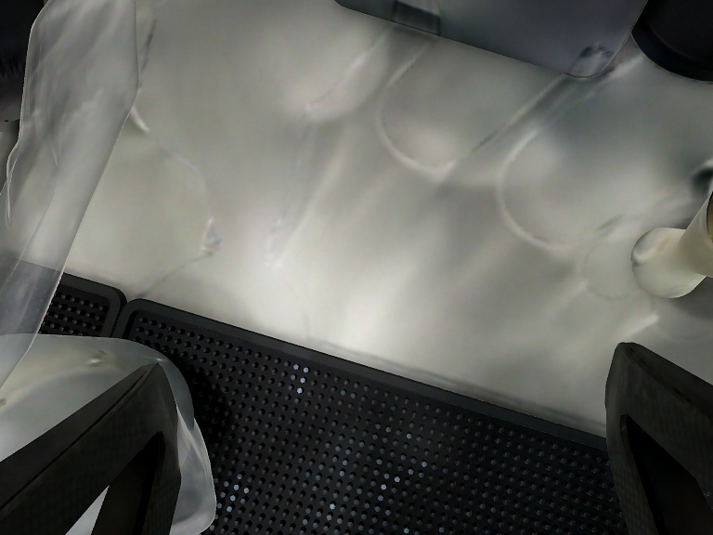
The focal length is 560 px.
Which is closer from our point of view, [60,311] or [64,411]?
[64,411]

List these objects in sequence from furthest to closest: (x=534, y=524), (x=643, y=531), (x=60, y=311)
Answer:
1. (x=60, y=311)
2. (x=534, y=524)
3. (x=643, y=531)

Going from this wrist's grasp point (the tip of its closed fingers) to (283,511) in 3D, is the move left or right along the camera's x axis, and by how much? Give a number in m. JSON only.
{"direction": "left", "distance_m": 0.047}

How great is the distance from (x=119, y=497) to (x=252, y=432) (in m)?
0.25

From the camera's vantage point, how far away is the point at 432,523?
31.6cm

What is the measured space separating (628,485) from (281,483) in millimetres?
272

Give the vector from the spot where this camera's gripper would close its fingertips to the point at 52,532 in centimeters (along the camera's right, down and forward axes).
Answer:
(-4.1, 1.0, -3.4)

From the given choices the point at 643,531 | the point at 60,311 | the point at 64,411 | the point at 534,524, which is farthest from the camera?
the point at 60,311

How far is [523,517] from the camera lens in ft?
1.03

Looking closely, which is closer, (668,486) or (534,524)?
(668,486)

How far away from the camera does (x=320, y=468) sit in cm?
32.3

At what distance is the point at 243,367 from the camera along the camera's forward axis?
0.34m

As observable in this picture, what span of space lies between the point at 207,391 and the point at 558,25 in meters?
0.30

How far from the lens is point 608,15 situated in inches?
11.88

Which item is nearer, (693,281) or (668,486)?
(668,486)

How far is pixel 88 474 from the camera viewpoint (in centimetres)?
7.4

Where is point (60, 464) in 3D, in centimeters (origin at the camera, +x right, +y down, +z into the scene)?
(-3.6, 2.4, 6.8)

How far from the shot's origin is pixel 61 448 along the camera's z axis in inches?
2.84

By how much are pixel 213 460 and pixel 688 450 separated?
0.999ft

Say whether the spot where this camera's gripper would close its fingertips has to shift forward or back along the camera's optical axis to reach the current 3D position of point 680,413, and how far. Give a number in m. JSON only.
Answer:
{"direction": "back", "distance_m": 0.026}

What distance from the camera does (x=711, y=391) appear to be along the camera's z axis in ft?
0.25

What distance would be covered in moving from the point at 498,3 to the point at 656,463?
300 mm

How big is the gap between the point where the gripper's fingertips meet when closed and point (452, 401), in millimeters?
237

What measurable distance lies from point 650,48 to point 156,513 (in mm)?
385

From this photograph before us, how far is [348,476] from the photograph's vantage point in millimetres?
328

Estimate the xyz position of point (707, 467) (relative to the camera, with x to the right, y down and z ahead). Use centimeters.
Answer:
(4.4, 2.5, 6.9)

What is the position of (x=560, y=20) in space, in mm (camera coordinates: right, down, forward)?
(117, -141, 318)
